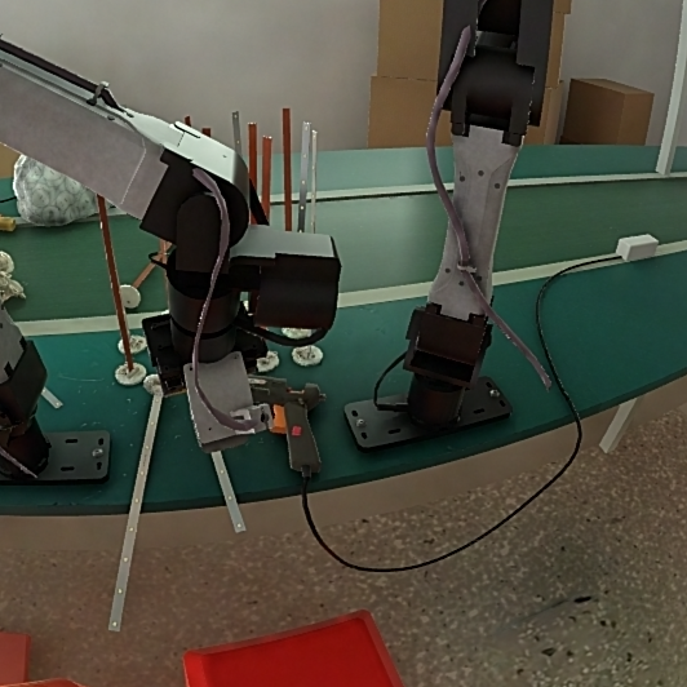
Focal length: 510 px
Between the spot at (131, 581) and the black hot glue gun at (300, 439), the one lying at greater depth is the spot at (131, 581).
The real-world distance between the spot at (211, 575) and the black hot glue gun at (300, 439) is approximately 793 mm.
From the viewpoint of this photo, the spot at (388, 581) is 1159 mm away.
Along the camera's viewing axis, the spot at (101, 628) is 962 mm out.
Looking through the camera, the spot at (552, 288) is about 851 mm away.
